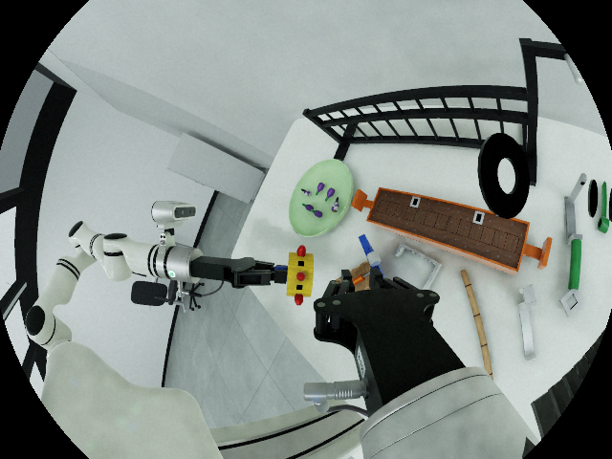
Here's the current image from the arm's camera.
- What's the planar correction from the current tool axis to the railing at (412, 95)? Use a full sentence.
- The sideways and vertical offset from the gripper's axis to the railing at (412, 95) is 9.5 cm right and 22.1 cm up.
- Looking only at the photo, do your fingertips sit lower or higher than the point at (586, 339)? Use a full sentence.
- In the photo, the fingertips appear higher than the point at (586, 339).
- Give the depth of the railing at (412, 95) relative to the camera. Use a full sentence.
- The z-distance from the camera to the railing is 23.5 cm.
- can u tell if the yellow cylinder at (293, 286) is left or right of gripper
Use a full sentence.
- The yellow cylinder lies to the gripper's left.
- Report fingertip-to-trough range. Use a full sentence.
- The Euclidean distance from the gripper fingertips to the trough is 16.6 cm.
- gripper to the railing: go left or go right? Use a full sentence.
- To line up with the railing, the gripper must shift right.
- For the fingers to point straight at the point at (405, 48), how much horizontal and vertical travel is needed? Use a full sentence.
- You point straight at the point at (405, 48) after moving 11.7 cm right and 33.8 cm up.
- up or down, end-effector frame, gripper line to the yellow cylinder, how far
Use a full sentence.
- In the gripper frame, the vertical correction needed to align with the yellow cylinder is 5.0 cm down.
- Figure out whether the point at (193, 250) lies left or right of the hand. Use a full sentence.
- Horizontally, the point at (193, 250) is offset from the gripper to the left.
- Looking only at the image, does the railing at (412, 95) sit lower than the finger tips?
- No.
